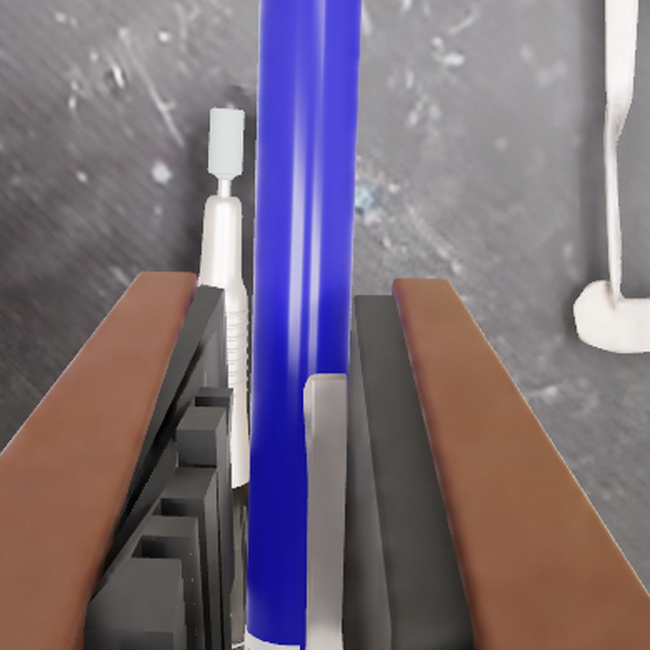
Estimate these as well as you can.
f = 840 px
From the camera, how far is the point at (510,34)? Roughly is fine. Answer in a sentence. From where the picture was taken, the point at (510,34) is about 16 cm away.
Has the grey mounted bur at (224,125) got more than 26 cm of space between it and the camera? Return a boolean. False
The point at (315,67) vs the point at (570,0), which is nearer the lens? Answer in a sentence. In the depth comparison of the point at (315,67) and the point at (570,0), the closer one is the point at (315,67).
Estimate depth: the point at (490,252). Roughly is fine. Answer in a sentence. The distance between the lens and the point at (490,252) is 17 cm.
